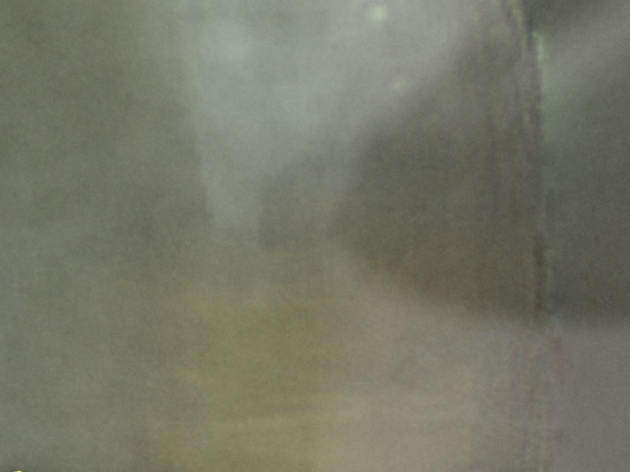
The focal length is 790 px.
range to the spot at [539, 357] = 5.5 inches
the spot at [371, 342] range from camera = 5.4 inches
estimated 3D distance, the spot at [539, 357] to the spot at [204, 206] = 2.5 inches
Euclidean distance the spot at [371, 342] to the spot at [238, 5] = 2.4 inches
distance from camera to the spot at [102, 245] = 5.3 inches
